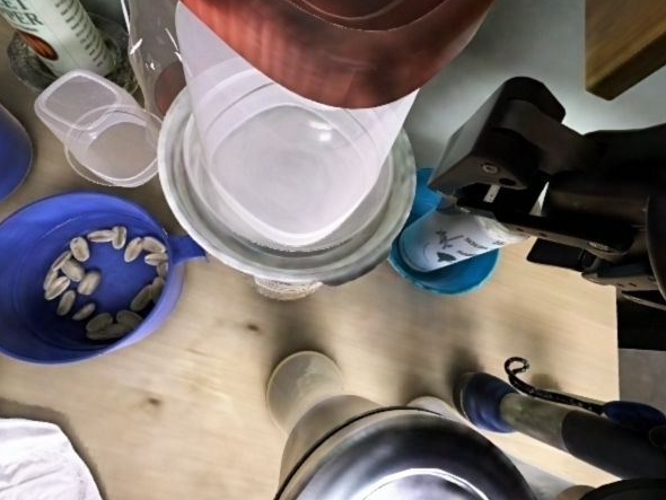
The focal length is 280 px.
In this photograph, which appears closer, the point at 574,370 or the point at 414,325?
the point at 414,325

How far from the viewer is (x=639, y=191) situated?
70 mm

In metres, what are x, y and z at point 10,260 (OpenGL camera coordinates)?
(-0.210, -0.007, -0.185)

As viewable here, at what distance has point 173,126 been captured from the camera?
0.10m

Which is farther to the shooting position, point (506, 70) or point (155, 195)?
point (155, 195)

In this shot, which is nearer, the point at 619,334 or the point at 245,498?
the point at 245,498

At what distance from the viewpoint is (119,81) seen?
23.4 cm

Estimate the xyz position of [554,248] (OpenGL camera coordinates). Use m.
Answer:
(0.136, 0.001, -0.174)

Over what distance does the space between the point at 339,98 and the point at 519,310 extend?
0.32 m

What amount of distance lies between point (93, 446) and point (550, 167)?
0.987 feet

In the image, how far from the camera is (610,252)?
97 millimetres

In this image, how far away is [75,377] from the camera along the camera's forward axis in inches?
7.92

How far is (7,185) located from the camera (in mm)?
209

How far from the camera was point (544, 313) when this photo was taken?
29.7 cm

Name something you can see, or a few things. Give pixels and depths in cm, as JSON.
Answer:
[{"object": "little tub", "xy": [120, 142], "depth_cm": 20.2}, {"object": "blue container", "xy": [18, 281], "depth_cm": 19.0}]

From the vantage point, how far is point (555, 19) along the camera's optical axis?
172 millimetres

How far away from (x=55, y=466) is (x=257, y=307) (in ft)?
0.52

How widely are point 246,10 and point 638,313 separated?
0.87m
